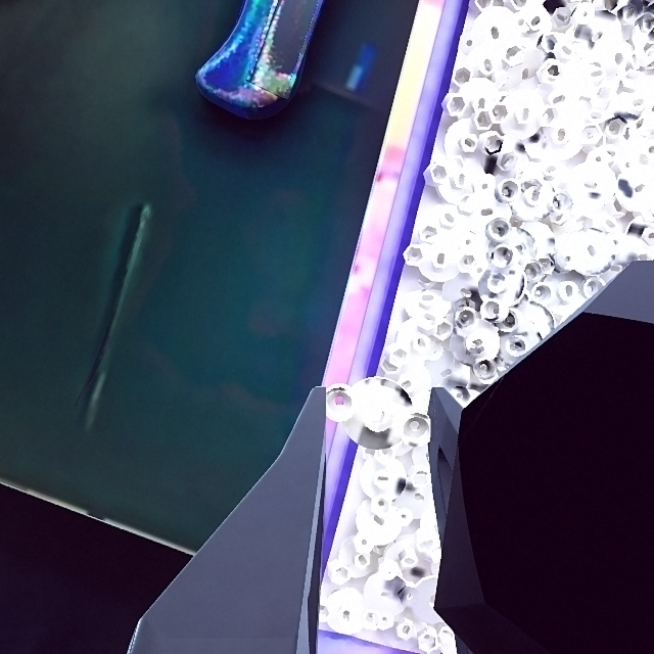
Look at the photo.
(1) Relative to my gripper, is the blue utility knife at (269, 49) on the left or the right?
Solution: Left for the blue utility knife at (269, 49).
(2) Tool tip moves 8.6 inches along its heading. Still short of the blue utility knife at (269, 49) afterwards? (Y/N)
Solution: N
